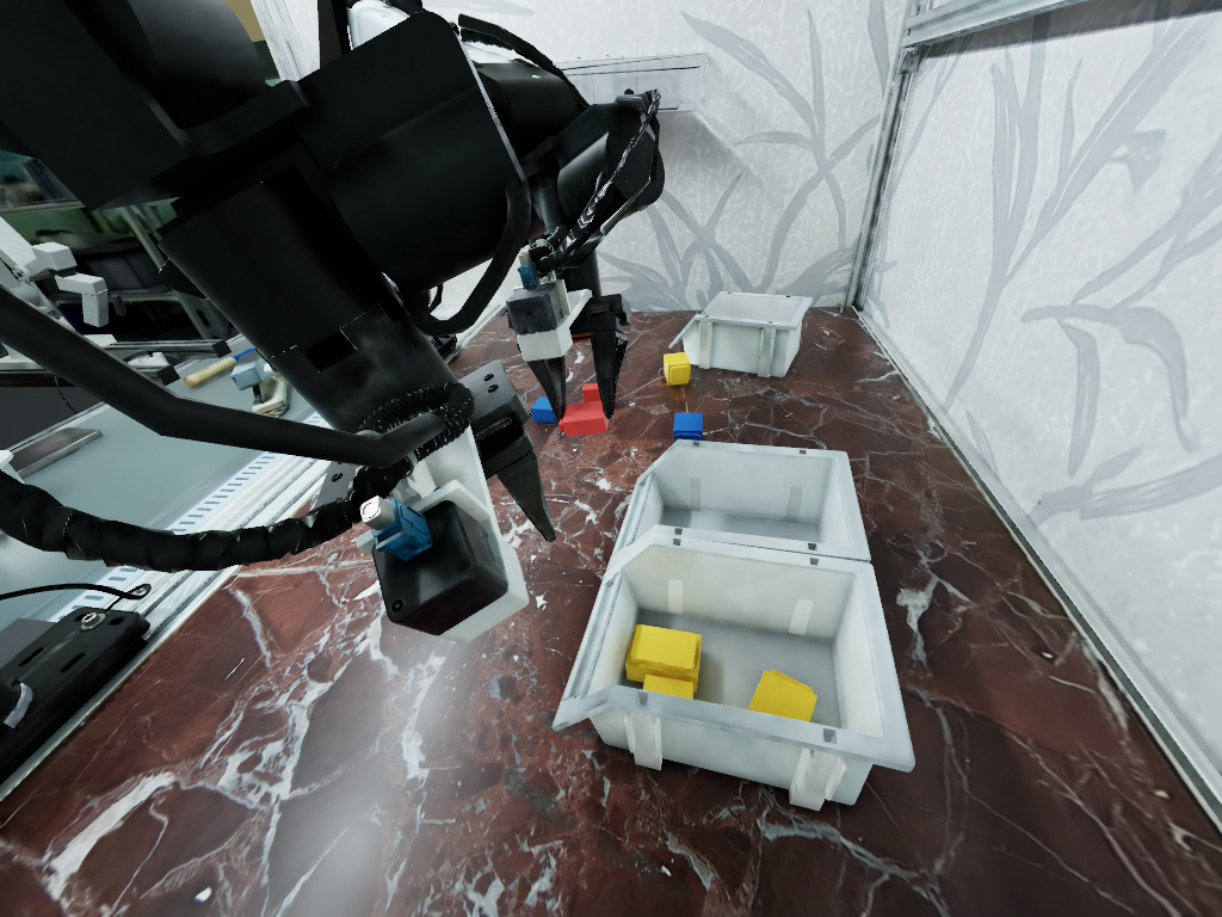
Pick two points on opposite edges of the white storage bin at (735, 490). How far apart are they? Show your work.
Actual span ≈ 18.4 cm
Edge pixels: (628, 506), (856, 497)
Apparent span = √((856 − 628)² + (506 − 497)²) = 228 px
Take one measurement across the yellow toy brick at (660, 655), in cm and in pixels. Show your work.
Actual span ≈ 4.7 cm
Edge pixels: (629, 650), (699, 663)
Apparent span = √((699 − 629)² + (663 − 650)²) = 71 px
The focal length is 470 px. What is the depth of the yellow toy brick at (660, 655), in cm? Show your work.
Depth = focal length × actual span / apparent span = 470 × 4.7 / 71 = 31.1 cm
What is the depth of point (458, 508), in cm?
15.7
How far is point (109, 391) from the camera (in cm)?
8.6
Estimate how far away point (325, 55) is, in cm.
46.2
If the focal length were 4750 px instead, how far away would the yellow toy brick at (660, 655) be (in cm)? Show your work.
Depth = focal length × actual span / apparent span = 4750 × 4.7 / 71 = 314.4 cm
